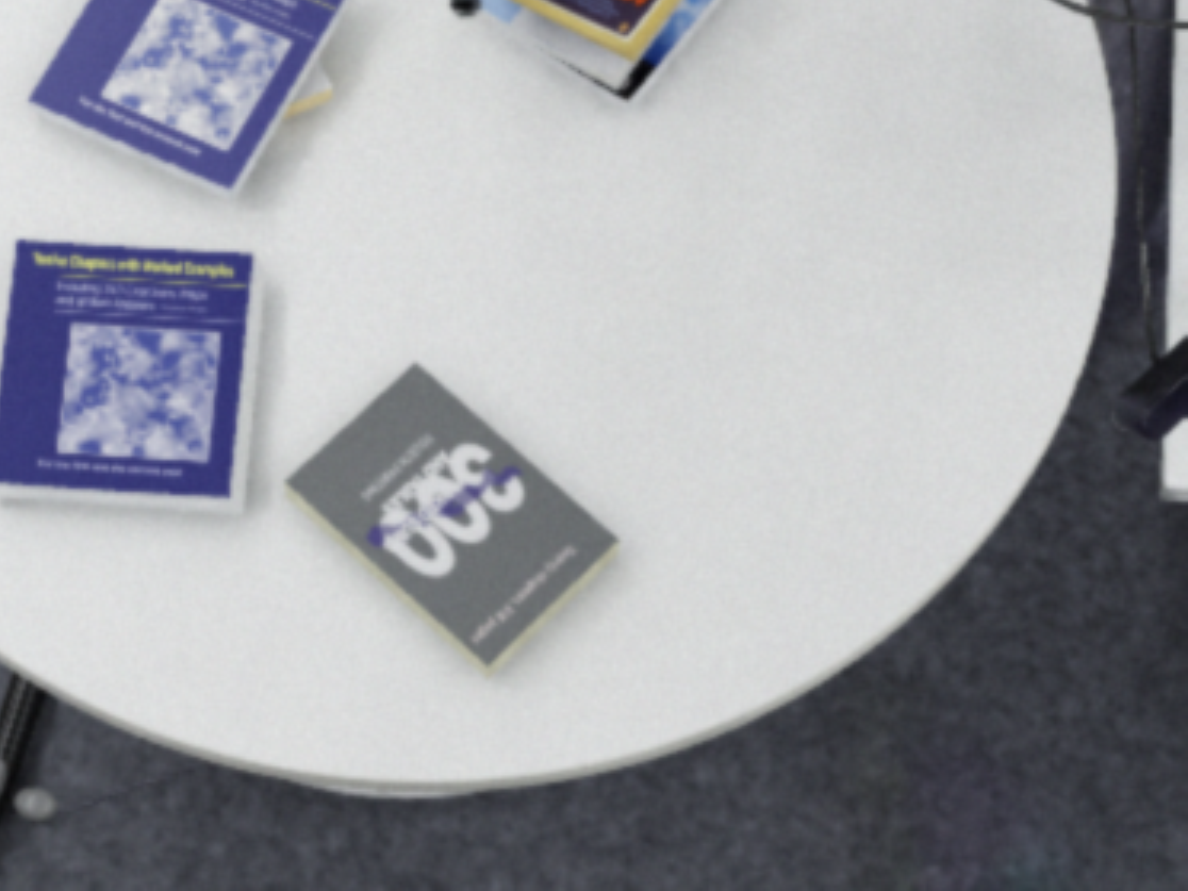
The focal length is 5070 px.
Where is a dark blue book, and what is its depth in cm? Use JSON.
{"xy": [84, 356], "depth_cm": 425.4}
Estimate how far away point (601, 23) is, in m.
4.369
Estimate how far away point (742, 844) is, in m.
4.804
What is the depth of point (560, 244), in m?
4.334
